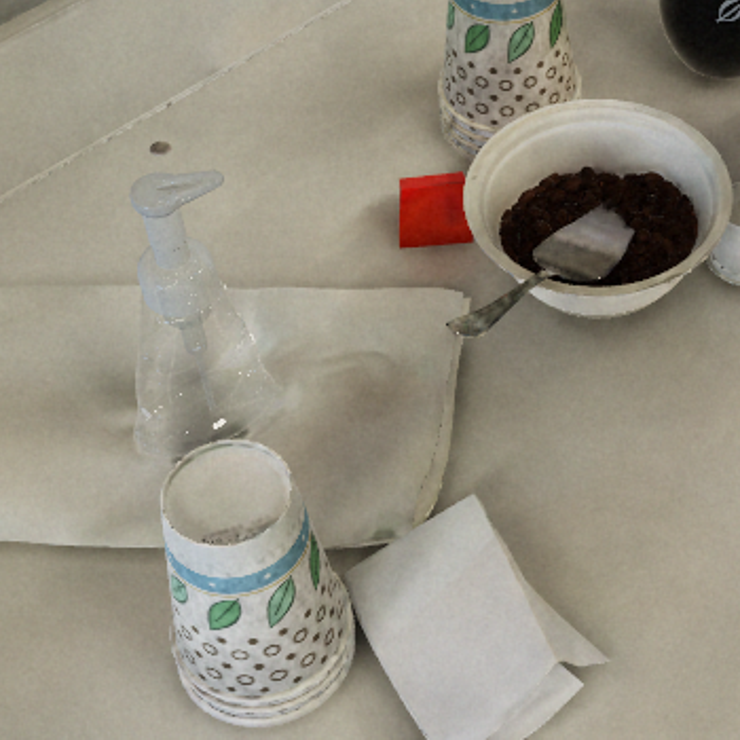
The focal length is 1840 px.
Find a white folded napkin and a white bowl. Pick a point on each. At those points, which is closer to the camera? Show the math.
White folded napkin: pixel (436, 652), depth ≈ 89.7 cm
White bowl: pixel (690, 157), depth ≈ 109.7 cm
Comparison: 89.7 < 109.7
Closer to the camera: white folded napkin
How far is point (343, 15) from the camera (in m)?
1.26
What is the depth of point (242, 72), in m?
1.22
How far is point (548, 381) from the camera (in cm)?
104.8
